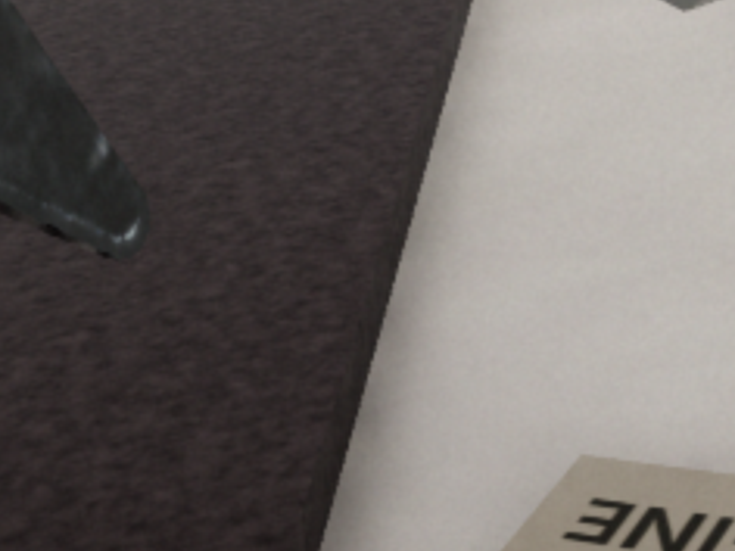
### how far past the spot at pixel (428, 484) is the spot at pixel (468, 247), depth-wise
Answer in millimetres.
64 millimeters

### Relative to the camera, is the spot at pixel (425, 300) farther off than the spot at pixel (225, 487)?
Yes

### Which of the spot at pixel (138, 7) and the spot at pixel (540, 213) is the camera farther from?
The spot at pixel (138, 7)

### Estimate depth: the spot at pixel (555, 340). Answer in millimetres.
286 millimeters

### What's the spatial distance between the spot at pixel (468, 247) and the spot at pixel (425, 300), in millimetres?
18 millimeters

